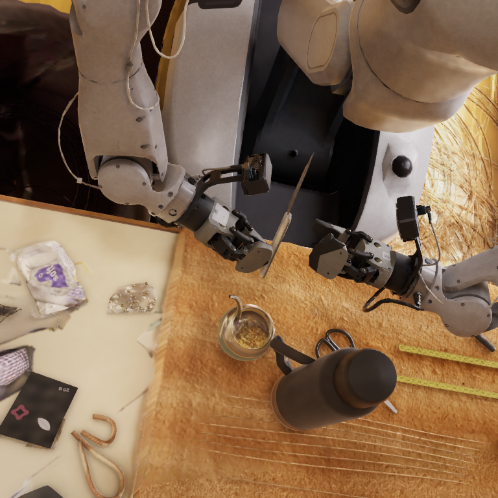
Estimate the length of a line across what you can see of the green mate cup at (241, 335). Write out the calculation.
Actual size: about 8.5 cm
Endpoints: (232, 357), (256, 305)
Apparent size = sqrt((256 - 232)^2 + (357 - 305)^2) = 57 px
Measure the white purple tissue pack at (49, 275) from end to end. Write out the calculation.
Actual size: about 11.0 cm
Endpoints: (34, 243), (66, 309)
Apparent size = sqrt((66 - 34)^2 + (309 - 243)^2) = 73 px
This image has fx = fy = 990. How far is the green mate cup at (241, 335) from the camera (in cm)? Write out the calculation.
Depth = focal length * actual size / apparent size = 990 * 8.5 / 57 = 147.6 cm
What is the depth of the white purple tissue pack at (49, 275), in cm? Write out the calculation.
Depth = focal length * actual size / apparent size = 990 * 11.0 / 73 = 149.2 cm
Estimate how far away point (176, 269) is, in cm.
153.8
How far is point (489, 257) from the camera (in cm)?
146.0
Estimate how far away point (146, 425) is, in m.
1.468
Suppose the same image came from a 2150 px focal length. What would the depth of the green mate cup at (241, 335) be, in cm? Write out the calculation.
Depth = focal length * actual size / apparent size = 2150 * 8.5 / 57 = 320.6 cm
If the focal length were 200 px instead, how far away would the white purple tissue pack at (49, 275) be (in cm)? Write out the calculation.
Depth = focal length * actual size / apparent size = 200 * 11.0 / 73 = 30.1 cm
